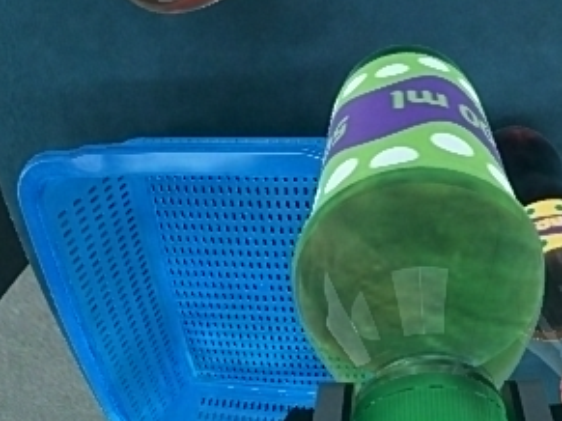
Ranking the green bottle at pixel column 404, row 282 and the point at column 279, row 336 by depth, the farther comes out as the point at column 279, row 336.
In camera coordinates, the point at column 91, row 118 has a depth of 17in.
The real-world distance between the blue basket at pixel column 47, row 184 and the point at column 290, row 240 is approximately 8in.
